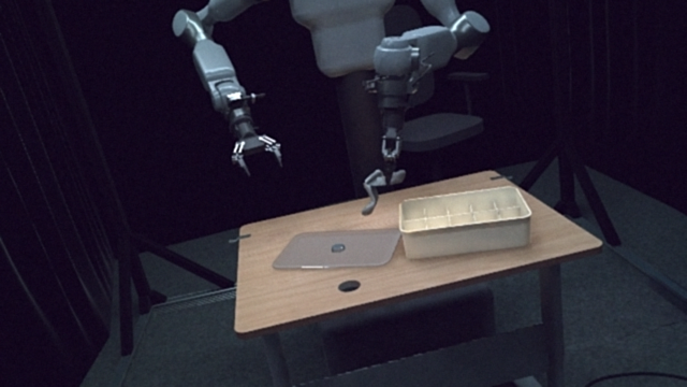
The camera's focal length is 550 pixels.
(1) How much further from the camera does point (x=75, y=286) appear to be than the translucent box lid seen at (x=333, y=242)?
Solution: 2.9 ft
(2) Estimate the true distance between the translucent box lid seen at (x=333, y=242) and the cream divided box seen at (x=435, y=215).
Solution: 0.9 ft
(3) How far is the cream divided box seen at (x=435, y=215) from where the picture was taken?
Solution: 4.6 ft
(4) What's the depth of point (x=293, y=3) in this frame?
Solution: 5.2 ft
(5) Is point (x=371, y=39) nearer to the point the photo was taken from than point (x=93, y=139)? Write 1 for yes and 0 for no.
Solution: 1
(6) Range to point (x=672, y=37)?
Solution: 7.9 ft
(7) i need the depth for point (x=14, y=52)
Solution: 7.9 ft
